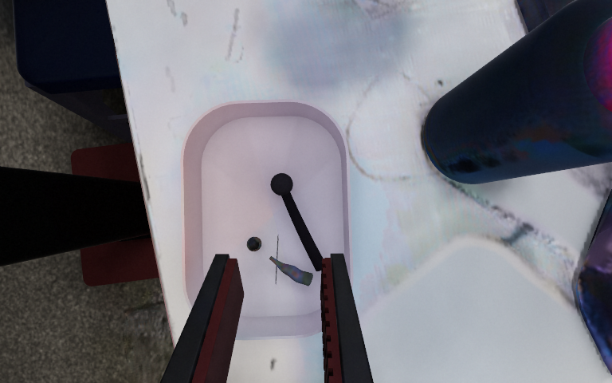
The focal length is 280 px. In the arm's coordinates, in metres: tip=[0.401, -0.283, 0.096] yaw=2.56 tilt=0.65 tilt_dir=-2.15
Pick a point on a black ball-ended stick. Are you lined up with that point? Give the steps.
Black ball-ended stick: pixel (278, 182)
Going straight down, the gripper lands at: (291, 245)
Offset right in the image ≈ -0.008 m
Offset up in the image ≈ 0.041 m
Image right, in the arm's axes = (cos(yaw), sin(yaw)) = (cos(2.56), sin(2.56)) = (-0.836, 0.549)
Image up, in the arm's axes = (-sin(yaw), cos(yaw)) = (-0.549, -0.836)
Move = offset right × image right + offset up × image up = -0.008 × (-0.836, 0.549) + 0.041 × (-0.549, -0.836) = (-0.016, -0.039) m
Goal = tip + move = (0.401, -0.283) + (-0.016, -0.039) = (0.385, -0.322) m
Length of the move = √((-0.016)² + (-0.039)²) = 0.042 m
Lined up (within 0.02 m)? 0.042 ≥ 0.02, so no
